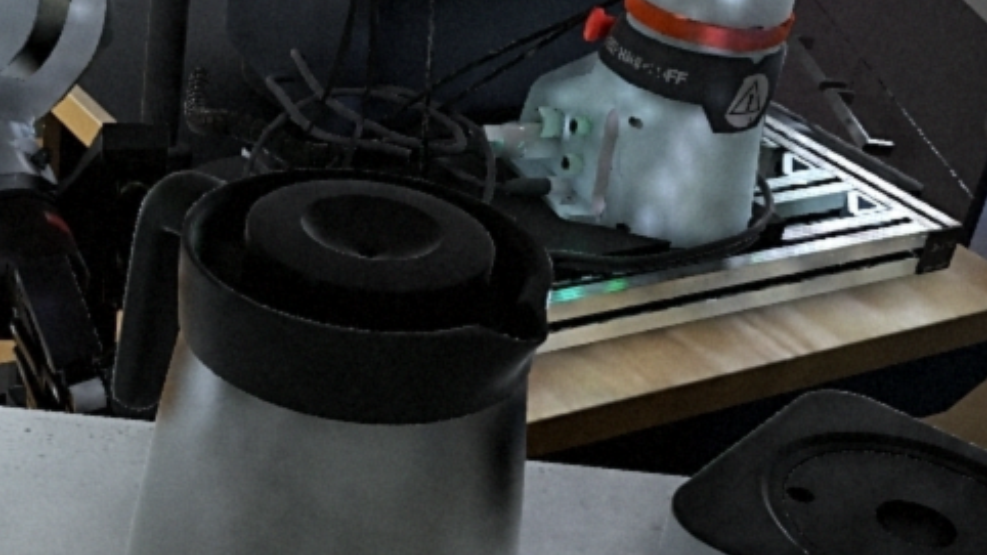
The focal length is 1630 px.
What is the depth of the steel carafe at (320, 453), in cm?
59.4
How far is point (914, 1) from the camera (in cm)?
186.0
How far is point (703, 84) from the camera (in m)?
1.119
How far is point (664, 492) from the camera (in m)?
0.783
